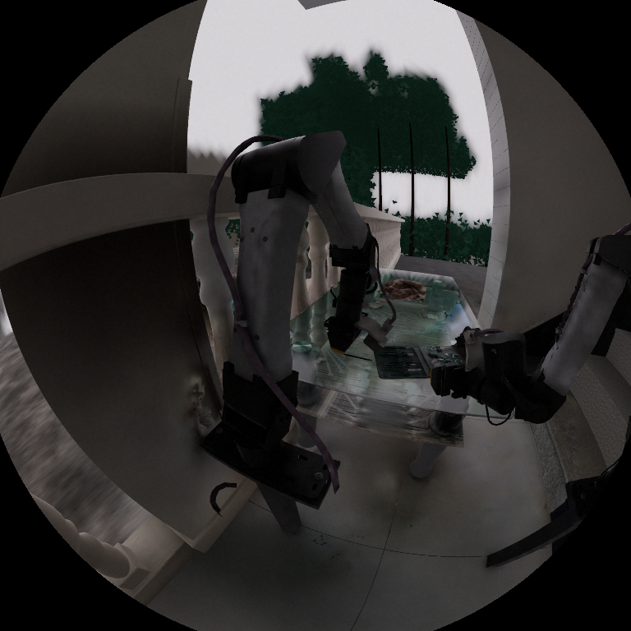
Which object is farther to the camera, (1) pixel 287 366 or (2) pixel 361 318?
(2) pixel 361 318

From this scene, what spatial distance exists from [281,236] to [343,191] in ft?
0.521

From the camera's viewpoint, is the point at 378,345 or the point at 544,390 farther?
the point at 378,345

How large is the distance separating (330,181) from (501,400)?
1.306 ft

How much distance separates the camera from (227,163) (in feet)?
0.642

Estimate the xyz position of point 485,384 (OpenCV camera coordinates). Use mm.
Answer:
(277, 113, 295)

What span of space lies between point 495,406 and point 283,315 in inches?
13.36

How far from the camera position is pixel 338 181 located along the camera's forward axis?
27.8 centimetres

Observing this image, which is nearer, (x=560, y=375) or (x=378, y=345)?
(x=560, y=375)

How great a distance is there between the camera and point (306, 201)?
22.0 cm

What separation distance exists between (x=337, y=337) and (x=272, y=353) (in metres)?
0.290

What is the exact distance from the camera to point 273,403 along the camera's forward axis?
0.233 metres

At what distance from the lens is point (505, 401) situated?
252 millimetres

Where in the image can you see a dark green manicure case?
(424,359)

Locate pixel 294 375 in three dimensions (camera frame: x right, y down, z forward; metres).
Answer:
(-0.024, 0.070, 0.262)

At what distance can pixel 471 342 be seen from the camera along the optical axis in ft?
1.139

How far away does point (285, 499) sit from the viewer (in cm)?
33.9

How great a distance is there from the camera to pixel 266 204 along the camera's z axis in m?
0.196
